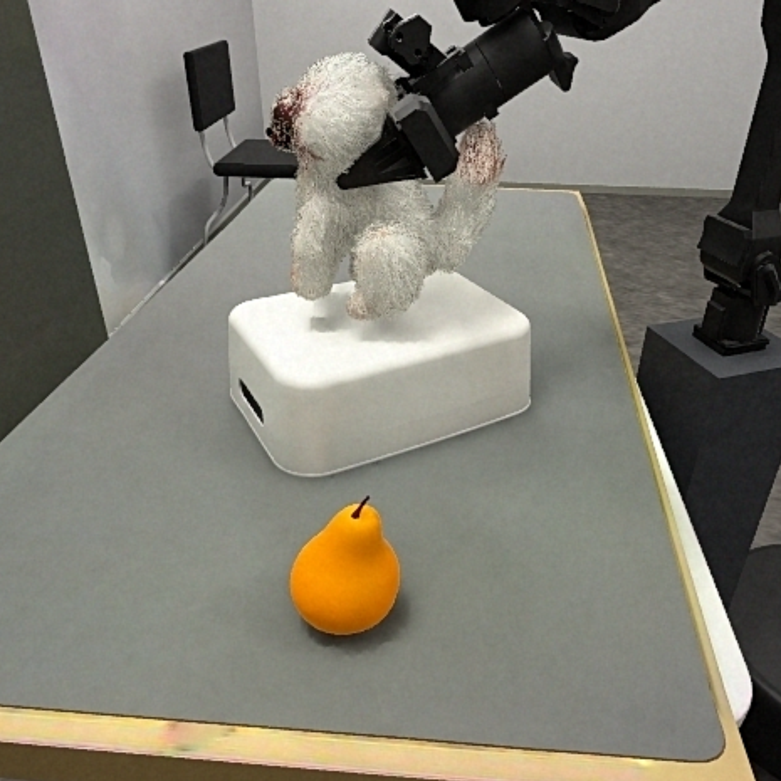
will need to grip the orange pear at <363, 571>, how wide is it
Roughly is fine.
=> ~7 centimeters
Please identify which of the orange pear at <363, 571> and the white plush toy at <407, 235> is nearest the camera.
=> the orange pear
